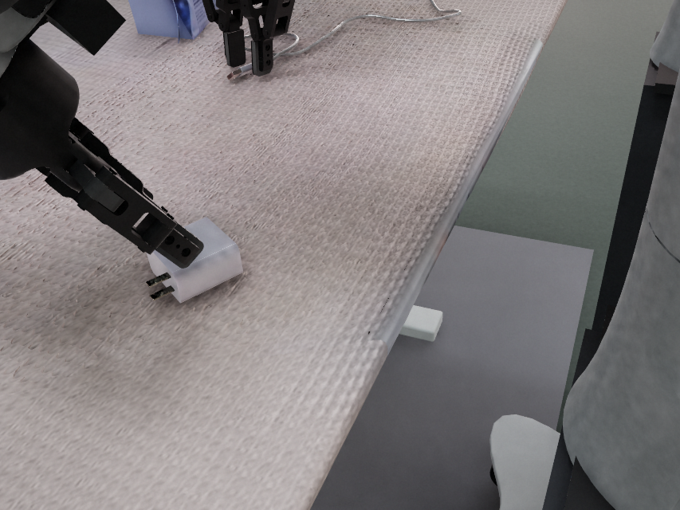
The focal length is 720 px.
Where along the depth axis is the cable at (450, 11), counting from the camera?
~33.8 in

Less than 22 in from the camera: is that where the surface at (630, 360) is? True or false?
true

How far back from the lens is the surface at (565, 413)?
~15.5 in

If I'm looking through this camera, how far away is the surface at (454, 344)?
~58.2 in

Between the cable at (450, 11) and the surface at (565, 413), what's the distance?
~23.6 in

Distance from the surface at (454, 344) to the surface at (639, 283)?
~46.7 in

